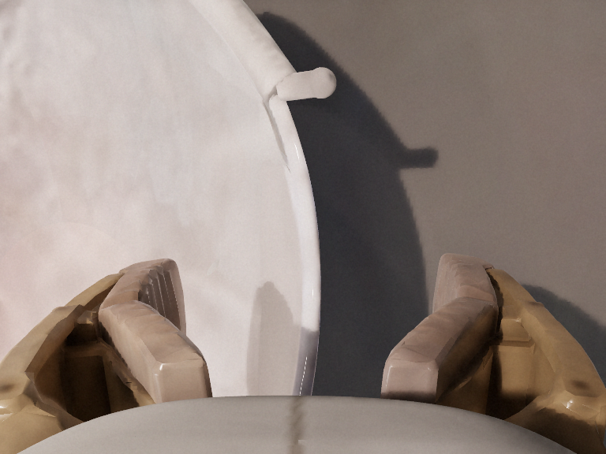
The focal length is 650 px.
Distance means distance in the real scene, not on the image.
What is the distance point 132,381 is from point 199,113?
153 mm

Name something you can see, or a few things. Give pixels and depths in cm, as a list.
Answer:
- white bowl [302,293]: 18.0 cm

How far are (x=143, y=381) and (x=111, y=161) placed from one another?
0.191 m

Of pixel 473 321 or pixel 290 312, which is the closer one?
pixel 473 321

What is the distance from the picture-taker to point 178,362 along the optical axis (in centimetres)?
9.9

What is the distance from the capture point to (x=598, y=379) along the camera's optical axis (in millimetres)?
95

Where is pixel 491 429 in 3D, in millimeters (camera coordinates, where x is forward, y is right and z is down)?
(62, 18, 19)

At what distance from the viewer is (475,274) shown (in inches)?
5.87

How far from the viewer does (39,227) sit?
11.85 inches

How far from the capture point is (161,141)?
0.867ft

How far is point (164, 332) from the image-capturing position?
107 millimetres

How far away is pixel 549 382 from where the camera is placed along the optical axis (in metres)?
0.115

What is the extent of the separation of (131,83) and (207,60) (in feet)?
0.168

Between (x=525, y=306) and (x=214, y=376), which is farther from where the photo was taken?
(x=214, y=376)

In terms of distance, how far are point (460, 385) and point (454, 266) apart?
0.051m

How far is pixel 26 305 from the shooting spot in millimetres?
301

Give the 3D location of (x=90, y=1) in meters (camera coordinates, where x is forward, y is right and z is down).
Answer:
(0.254, -0.084, -0.089)

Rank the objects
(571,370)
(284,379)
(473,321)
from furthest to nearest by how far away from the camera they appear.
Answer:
(284,379) > (473,321) > (571,370)
